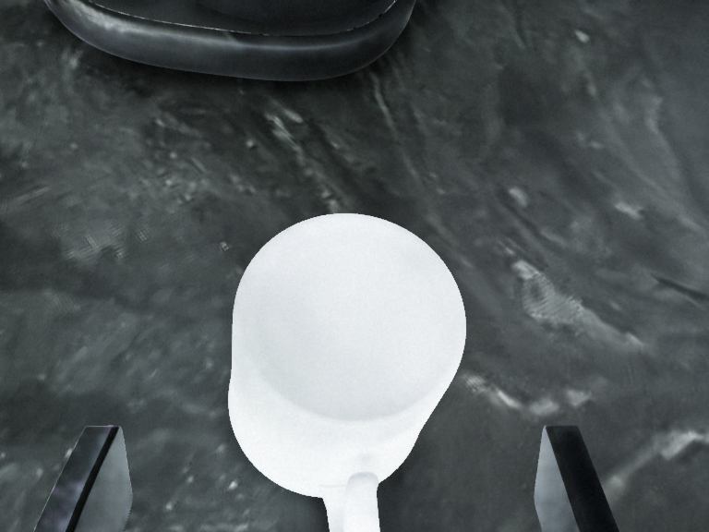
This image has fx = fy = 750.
further back: the surface at <66, 66> or the white mug at <308, 320>: The surface at <66, 66>.
deeper object, the surface at <547, 32> vs the surface at <419, 274>: The surface at <547, 32>.
range to the surface at <215, 70>: 329 millimetres.
range the surface at <359, 414> to the white mug at <308, 320>: 29 millimetres.
camera-to-surface at <352, 323> distance: 205 millimetres.
the surface at <400, 481> depth: 270 millimetres.
real distance the surface at <547, 32> to the surface at <66, 66>: 227 millimetres.
distance camera to the surface at <359, 414>: 193 millimetres.
